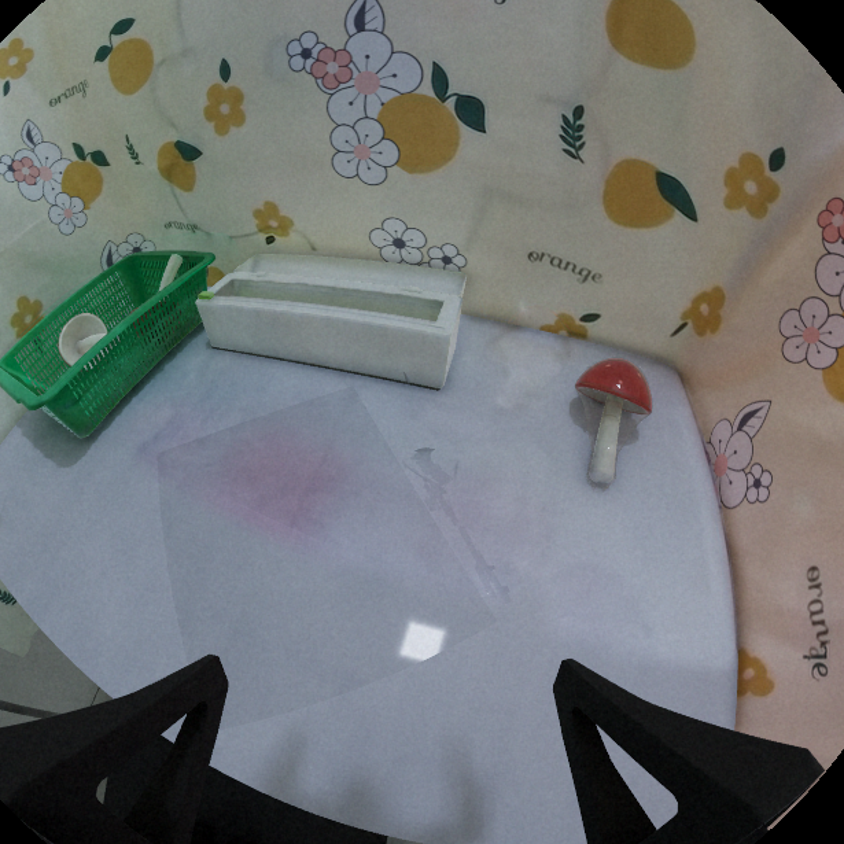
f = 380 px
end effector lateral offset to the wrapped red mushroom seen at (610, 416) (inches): right 8.5
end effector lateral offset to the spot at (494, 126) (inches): right 3.9
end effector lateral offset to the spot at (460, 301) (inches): right 2.9
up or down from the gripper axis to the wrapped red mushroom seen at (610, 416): up
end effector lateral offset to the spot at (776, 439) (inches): right 14.7
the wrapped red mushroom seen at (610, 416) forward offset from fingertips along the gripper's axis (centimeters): 26.8
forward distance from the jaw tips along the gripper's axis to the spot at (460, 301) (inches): 14.5
